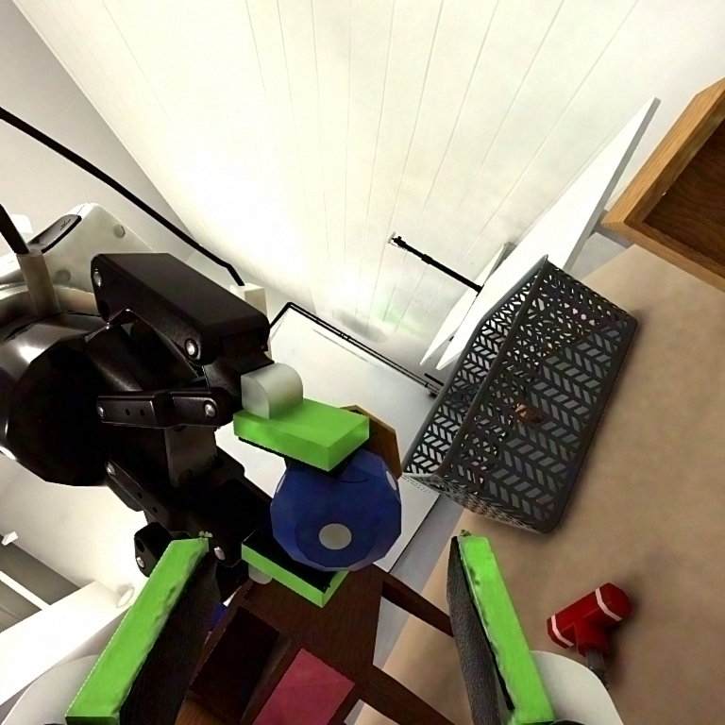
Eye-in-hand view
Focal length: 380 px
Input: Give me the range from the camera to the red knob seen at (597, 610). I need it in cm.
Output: 25.9 centimetres
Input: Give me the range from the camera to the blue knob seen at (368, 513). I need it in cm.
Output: 10.3 centimetres
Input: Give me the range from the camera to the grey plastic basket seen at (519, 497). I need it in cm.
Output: 37.4 centimetres
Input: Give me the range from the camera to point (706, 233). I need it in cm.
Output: 28.1 centimetres
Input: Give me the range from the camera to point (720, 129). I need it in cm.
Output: 26.1 centimetres
